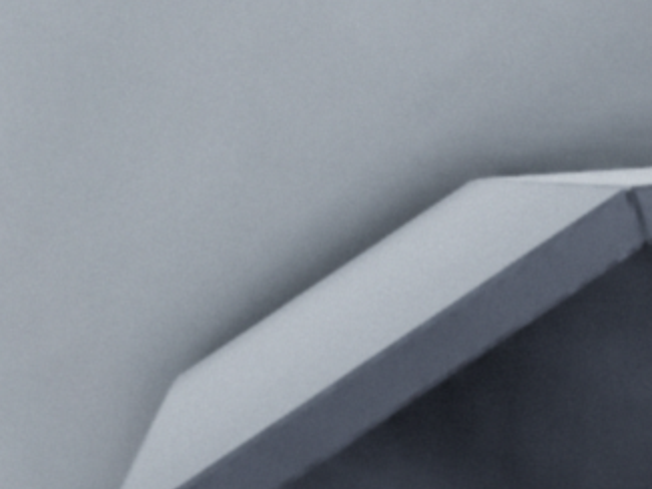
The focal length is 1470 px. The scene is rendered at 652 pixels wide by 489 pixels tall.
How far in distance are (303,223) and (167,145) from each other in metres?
0.014

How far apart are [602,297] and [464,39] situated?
0.026 metres

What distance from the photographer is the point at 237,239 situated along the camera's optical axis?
0.133 metres

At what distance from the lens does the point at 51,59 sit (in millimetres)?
132

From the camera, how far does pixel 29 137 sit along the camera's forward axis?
0.132 m

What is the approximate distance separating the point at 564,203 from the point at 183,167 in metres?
0.058

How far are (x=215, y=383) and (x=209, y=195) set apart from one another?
0.030m

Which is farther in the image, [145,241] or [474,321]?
[145,241]

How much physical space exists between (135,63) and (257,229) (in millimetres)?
18

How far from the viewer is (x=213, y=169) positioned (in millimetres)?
133

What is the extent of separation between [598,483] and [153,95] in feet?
0.174

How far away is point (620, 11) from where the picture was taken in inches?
5.25

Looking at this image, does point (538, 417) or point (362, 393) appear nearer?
point (362, 393)

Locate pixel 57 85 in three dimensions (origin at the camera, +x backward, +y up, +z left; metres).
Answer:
(-0.132, 0.014, 0.024)

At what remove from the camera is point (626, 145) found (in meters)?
0.134

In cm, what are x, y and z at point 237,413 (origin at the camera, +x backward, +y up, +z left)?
(-8.5, -1.0, 0.5)

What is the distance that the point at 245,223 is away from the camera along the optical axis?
0.133 m

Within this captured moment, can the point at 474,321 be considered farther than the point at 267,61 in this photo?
No

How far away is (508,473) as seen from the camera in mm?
131

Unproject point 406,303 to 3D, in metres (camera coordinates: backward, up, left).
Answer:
(-0.084, -0.003, -0.005)

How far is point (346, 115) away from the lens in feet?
0.436
